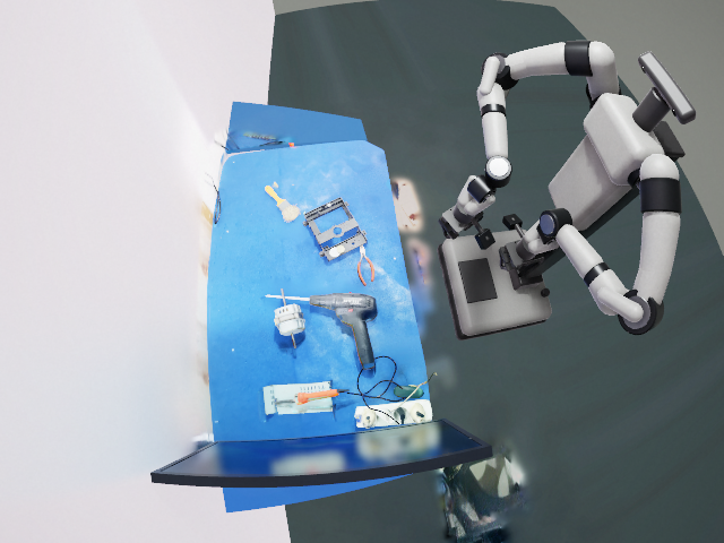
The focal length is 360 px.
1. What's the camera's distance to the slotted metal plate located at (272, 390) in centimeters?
90.2 centimetres
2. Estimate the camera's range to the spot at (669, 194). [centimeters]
45.4 centimetres
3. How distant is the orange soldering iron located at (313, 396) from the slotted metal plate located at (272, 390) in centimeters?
12.3 centimetres
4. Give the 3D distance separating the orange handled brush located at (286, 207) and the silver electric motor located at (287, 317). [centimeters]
36.5 centimetres
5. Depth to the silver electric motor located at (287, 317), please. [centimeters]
90.1 centimetres
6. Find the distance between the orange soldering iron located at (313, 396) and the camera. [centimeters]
87.1 centimetres
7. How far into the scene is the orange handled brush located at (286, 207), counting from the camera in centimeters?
107.8 centimetres
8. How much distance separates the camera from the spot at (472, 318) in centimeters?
151.0 centimetres
